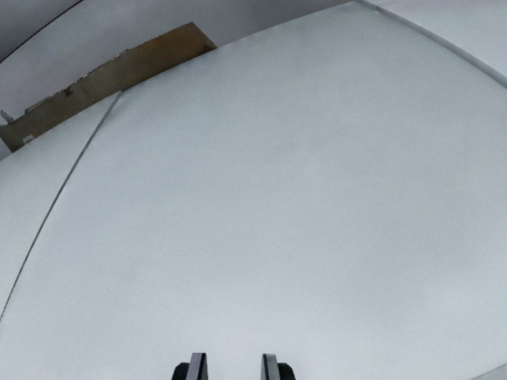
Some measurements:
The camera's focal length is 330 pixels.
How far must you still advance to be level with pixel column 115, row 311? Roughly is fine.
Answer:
10 cm
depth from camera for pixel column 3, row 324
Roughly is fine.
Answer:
28 cm
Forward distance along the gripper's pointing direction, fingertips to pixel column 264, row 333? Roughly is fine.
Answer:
4 cm
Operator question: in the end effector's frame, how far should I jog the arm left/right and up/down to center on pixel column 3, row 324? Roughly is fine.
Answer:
left: 26 cm and down: 8 cm
